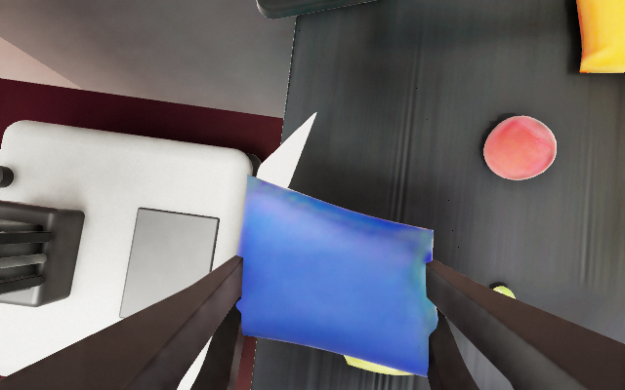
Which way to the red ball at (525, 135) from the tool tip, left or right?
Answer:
Right.
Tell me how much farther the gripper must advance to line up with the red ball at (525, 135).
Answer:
0.076 m.
